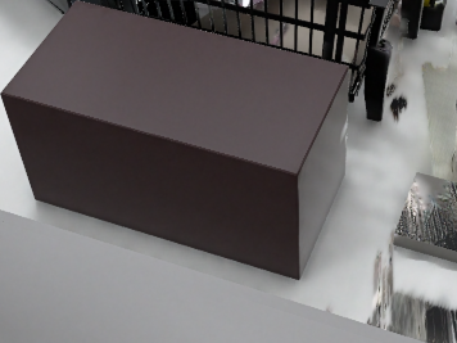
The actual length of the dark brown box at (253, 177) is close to 425 mm.
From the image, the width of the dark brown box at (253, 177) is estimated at 268 mm.
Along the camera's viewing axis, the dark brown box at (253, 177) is 1068 mm out.
